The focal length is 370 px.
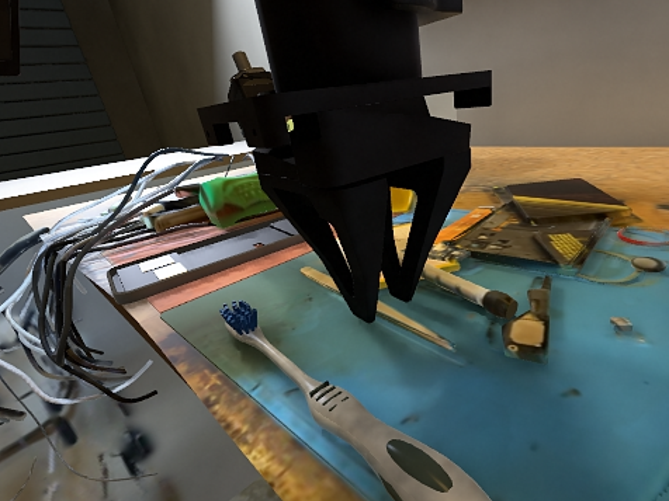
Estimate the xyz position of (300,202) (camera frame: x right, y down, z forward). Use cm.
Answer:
(-1.3, -2.0, 16.5)

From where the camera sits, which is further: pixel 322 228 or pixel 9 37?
pixel 9 37

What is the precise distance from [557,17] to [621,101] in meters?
0.150

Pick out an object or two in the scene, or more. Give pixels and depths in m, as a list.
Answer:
- electronic component (520, 334): 0.138 m
- dark cable (70, 281): 0.334 m

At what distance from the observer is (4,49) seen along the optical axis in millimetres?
331

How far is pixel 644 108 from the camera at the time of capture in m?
0.434

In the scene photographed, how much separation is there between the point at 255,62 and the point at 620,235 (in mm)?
1207

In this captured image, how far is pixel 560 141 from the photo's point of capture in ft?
1.748

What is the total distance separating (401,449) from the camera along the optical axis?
9.5 centimetres

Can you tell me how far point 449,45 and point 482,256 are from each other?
571 mm

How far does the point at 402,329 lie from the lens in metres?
0.165

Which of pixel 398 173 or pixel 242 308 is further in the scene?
pixel 242 308

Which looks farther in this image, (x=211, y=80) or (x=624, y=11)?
(x=211, y=80)

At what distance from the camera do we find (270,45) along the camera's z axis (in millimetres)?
132

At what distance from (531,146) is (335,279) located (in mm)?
544

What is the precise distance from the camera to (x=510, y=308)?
0.496 ft

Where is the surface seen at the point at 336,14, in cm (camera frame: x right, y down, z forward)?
(0.2, -7.0, 11.6)

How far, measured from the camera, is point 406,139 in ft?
0.424
